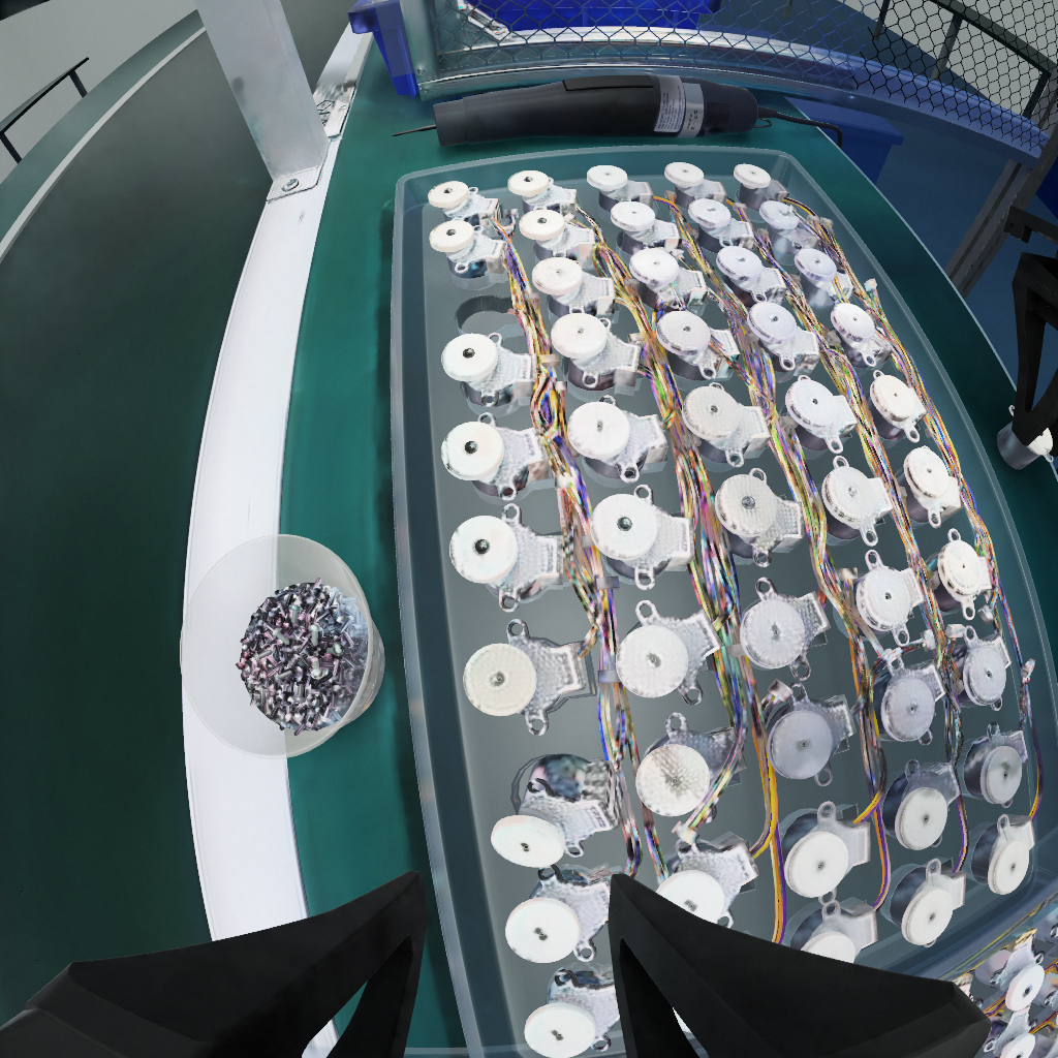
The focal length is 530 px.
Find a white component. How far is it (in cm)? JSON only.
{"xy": [634, 440], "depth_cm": 18.8}
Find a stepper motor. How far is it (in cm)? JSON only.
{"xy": [550, 929], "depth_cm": 12.4}
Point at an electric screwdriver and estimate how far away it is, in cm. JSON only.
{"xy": [511, 114], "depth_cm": 27.6}
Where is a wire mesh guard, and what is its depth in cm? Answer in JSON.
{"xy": [470, 58], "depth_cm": 28.9}
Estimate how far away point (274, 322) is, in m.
0.257
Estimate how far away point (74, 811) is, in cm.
17.1
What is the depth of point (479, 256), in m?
0.230
